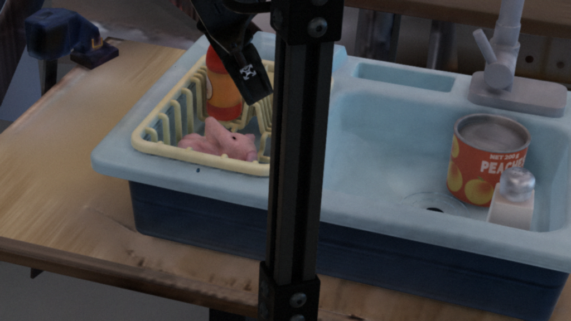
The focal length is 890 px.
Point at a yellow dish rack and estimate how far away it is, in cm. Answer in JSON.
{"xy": [256, 109], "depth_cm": 80.2}
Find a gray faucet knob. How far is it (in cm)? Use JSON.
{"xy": [499, 71], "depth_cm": 76.7}
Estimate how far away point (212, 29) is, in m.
0.682
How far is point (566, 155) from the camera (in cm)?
75.9
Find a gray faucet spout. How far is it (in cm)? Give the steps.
Location: (509, 27)
Edge pixels: (497, 19), (520, 24)
Span in the image = √((520 - 497)² + (24 - 19)²) = 24 px
Physical span ≈ 2.1 cm
Distance from the camera = focal length · physical span / span in the image = 890 · 2.1 / 24 = 77.9 cm
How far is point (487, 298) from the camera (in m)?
0.685
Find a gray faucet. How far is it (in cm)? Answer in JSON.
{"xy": [531, 96], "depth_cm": 80.6}
